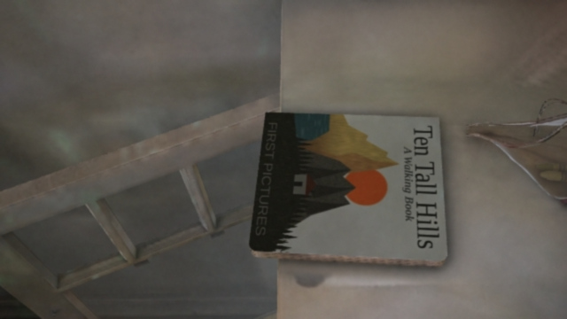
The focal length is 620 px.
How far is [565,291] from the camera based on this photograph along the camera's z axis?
1.791 feet

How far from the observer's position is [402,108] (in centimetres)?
66.4

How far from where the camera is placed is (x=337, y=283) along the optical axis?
1.846 ft

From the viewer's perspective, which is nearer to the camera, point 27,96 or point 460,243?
point 460,243

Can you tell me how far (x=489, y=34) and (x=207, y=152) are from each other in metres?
0.38

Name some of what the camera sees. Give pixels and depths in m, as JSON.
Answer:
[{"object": "book", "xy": [346, 204], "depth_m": 0.589}]

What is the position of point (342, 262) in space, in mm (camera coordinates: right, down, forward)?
(55, 96, 573)

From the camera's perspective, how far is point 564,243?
57.0cm

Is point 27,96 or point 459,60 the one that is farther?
point 27,96

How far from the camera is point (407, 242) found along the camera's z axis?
1.851ft

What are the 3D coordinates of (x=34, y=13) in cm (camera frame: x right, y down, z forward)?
(-32.5, -19.0, 80.5)

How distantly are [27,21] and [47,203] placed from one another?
0.24m

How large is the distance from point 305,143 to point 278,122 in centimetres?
3.9

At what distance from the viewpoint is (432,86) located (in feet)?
2.23

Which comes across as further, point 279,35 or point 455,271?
point 279,35

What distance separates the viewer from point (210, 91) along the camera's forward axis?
0.94 meters

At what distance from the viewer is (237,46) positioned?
0.85 m

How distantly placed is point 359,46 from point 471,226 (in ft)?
0.82
